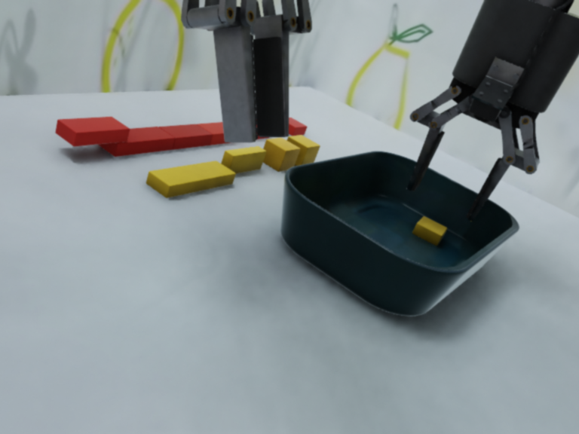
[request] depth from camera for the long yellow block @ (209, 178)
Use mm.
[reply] 525 mm.
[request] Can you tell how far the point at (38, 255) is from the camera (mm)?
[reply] 362 mm.
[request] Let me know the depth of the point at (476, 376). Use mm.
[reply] 414 mm.
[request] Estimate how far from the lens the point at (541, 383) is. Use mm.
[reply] 436 mm.
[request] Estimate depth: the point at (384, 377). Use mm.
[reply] 376 mm.
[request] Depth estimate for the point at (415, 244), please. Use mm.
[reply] 578 mm.
